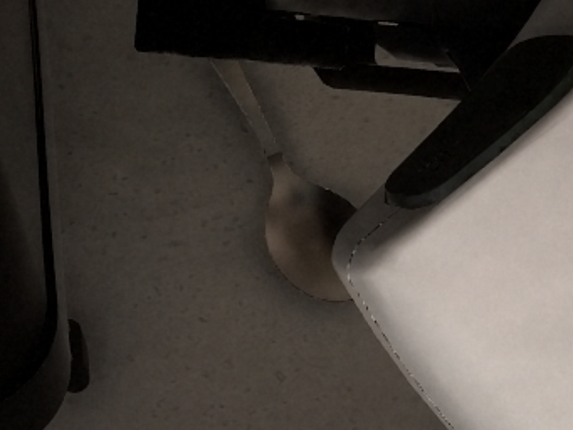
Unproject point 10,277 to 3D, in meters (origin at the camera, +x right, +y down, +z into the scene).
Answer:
(-0.065, 0.015, 0.407)

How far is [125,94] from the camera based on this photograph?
593 millimetres

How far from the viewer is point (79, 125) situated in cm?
58.7

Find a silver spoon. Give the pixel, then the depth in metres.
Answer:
[299,247], 0.556 metres

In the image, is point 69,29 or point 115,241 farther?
point 69,29

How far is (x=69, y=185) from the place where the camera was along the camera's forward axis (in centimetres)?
57.5

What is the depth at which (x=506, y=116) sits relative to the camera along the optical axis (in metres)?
0.225

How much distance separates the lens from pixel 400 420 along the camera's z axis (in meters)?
0.527

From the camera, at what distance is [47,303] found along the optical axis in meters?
0.445

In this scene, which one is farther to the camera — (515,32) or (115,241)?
(115,241)

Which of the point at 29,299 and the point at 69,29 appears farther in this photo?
the point at 69,29

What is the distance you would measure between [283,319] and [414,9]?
24.4 centimetres

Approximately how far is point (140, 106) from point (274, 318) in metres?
0.094

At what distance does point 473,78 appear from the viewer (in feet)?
0.974

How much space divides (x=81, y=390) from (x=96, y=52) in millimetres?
133

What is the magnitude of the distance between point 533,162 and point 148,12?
0.142 metres

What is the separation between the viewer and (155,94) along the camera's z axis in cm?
59.2

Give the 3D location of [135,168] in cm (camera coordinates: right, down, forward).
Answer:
(-5.0, -1.5, 57.7)
